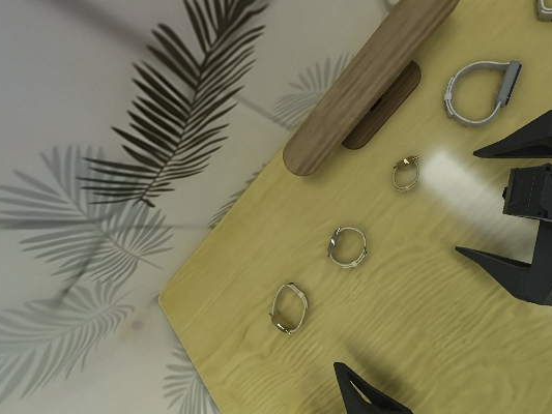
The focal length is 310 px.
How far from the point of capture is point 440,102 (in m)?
0.36

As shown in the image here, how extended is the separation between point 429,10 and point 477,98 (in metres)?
0.11

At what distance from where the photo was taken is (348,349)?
0.39m

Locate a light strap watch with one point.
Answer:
[337, 232]

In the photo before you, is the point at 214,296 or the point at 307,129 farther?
the point at 214,296

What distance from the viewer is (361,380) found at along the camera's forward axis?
30.4cm

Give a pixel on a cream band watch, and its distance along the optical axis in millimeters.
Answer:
(282, 326), 412 millimeters

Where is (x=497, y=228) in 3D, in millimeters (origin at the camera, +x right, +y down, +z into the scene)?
(240, 23, 320)

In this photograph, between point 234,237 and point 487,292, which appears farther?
point 234,237

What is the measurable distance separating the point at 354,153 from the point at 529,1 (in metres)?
0.24

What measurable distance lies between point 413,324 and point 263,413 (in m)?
0.26

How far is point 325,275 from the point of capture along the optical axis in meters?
0.42

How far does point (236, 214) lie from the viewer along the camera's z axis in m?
0.50

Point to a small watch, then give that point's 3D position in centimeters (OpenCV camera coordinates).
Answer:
[403, 165], at (15.1, -5.0, 35.4)

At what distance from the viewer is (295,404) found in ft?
1.40

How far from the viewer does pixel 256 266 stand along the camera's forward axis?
474mm

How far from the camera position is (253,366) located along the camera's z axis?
465 mm

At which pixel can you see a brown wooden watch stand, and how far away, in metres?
(384, 72), 0.329 metres

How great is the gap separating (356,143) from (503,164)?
0.543 feet

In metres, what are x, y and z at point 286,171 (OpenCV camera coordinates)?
(0.016, -0.054, 0.458)

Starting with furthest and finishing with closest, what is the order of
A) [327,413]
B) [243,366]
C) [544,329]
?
[243,366] > [327,413] > [544,329]
